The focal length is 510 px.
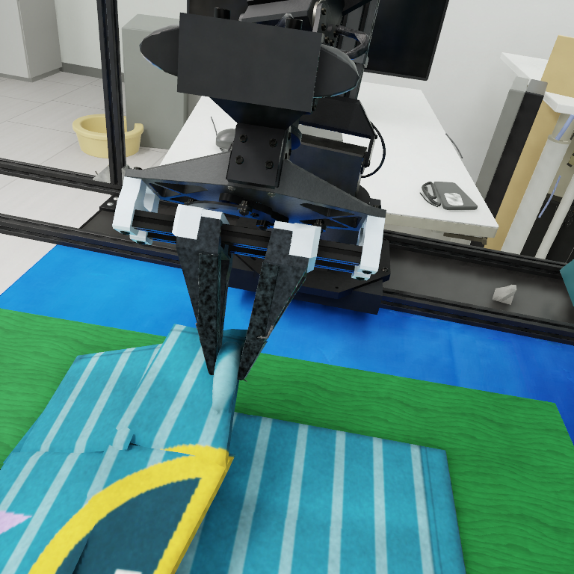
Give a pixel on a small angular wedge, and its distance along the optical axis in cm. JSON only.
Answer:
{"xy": [500, 294], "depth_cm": 70.1}

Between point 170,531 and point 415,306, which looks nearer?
point 170,531

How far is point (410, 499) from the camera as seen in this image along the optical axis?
1.036ft

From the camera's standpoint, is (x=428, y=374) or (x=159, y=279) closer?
(x=428, y=374)

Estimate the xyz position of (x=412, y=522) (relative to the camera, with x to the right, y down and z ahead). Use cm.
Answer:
(7.5, 14.0, 30.4)

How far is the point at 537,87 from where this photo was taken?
1386 mm

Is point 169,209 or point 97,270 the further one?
point 169,209

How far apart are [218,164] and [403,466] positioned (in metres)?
0.225

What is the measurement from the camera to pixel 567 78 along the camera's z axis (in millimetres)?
1675

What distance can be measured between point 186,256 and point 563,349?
53.9 centimetres

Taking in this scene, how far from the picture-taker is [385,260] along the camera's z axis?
2.107 feet

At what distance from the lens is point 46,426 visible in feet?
1.044

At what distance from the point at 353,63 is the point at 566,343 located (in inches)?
22.23

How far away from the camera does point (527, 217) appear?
180.1 centimetres

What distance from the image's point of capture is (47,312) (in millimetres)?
567

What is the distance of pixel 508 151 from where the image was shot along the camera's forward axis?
1.408 metres

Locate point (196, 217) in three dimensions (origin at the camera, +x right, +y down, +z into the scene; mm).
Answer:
(-49, -38, 278)

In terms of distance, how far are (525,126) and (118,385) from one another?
1365mm
